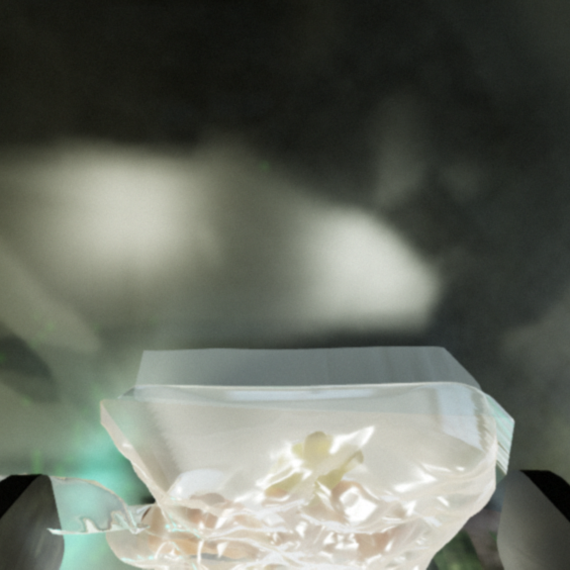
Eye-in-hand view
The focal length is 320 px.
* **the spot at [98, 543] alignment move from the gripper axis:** left by 75 millimeters, then down by 80 millimeters
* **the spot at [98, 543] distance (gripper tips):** 117 millimeters
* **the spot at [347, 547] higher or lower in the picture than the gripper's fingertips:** lower
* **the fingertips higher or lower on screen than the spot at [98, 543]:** higher
